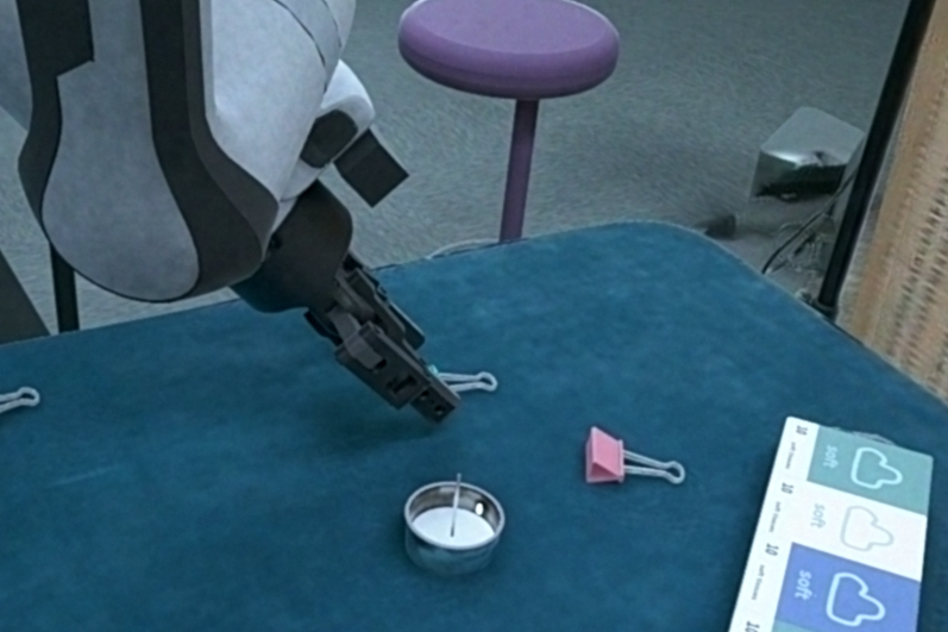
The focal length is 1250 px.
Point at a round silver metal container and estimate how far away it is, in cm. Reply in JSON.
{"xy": [434, 533], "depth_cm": 64.7}
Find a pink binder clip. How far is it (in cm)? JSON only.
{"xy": [610, 462], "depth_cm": 69.9}
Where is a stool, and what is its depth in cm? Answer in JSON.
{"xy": [522, 45], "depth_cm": 159.9}
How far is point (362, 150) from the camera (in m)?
0.611
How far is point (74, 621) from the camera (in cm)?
59.2
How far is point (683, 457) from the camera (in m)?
0.722
